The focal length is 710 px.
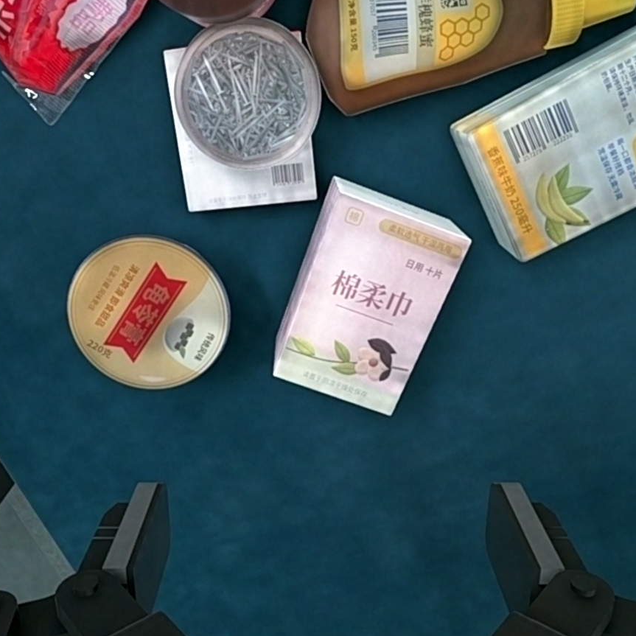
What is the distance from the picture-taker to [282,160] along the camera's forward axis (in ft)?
1.04

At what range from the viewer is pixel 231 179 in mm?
347

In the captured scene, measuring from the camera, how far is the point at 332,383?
348mm

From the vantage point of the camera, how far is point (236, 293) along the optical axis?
38.5 centimetres

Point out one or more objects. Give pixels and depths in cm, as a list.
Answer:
- round tapered container (150, 289): 33.1 cm

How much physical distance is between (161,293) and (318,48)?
5.23 inches

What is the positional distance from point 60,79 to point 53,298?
0.375 ft

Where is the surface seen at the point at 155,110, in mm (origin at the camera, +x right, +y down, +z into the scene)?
(-81, -103, 354)

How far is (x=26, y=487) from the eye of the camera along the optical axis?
42.1 centimetres

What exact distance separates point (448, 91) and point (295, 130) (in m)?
0.09

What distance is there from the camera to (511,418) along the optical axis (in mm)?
412

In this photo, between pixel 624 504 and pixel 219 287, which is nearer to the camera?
pixel 219 287

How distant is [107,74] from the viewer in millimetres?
348

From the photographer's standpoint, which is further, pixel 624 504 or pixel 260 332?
pixel 624 504

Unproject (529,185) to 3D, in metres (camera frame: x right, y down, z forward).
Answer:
(0.098, -0.061, 0.329)

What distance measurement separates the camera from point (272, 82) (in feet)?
1.01

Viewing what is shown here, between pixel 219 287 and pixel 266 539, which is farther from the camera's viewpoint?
pixel 266 539

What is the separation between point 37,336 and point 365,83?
22.3 centimetres
